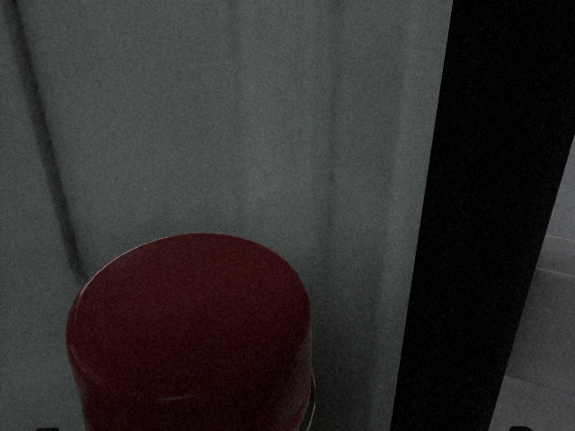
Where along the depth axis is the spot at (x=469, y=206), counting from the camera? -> The spot at (x=469, y=206) sits about 13.1 centimetres away.
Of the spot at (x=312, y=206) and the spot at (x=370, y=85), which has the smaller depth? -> Looks like the spot at (x=370, y=85).
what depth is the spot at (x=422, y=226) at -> The camera is 13.1 centimetres from the spot at (x=422, y=226).
